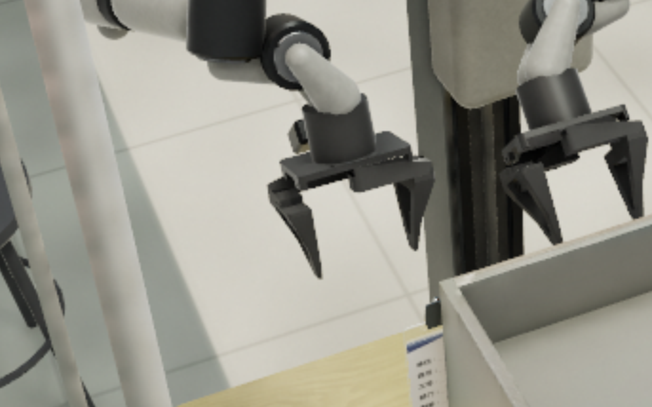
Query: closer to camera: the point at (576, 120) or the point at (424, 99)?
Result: The point at (576, 120)
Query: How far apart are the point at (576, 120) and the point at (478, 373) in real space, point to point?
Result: 26 cm
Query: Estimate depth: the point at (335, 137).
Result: 145 cm
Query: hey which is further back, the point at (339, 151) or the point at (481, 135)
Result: The point at (481, 135)
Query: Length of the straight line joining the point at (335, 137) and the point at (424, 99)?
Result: 67 cm
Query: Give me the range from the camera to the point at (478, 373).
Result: 135 cm
